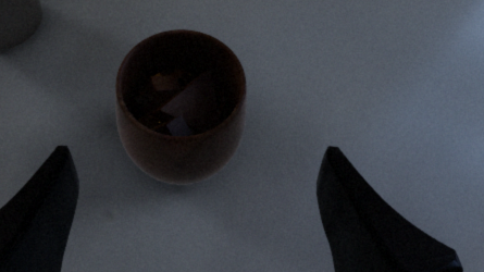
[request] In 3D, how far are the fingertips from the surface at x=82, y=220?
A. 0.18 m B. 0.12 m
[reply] B
